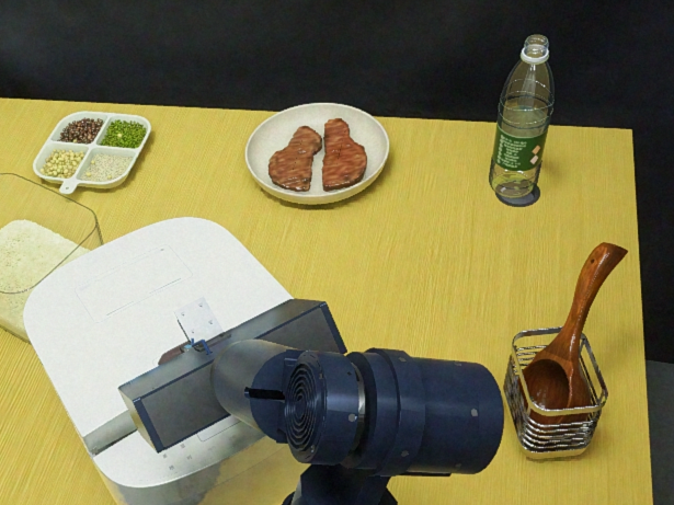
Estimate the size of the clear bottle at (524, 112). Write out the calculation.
Actual size ≈ 22.2 cm
Edges: (507, 197), (541, 35)
Apparent size = √((541 − 507)² + (197 − 35)²) = 166 px
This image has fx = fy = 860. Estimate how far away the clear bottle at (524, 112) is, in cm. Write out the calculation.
Distance from the camera = focal length × actual size ÷ apparent size = 860 × 22.2 ÷ 166 = 115.0 cm
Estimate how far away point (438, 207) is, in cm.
118.0
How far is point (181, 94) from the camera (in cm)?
154.3
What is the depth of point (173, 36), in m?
1.450
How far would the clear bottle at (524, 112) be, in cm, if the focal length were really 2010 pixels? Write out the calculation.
Distance from the camera = focal length × actual size ÷ apparent size = 2010 × 22.2 ÷ 166 = 268.8 cm
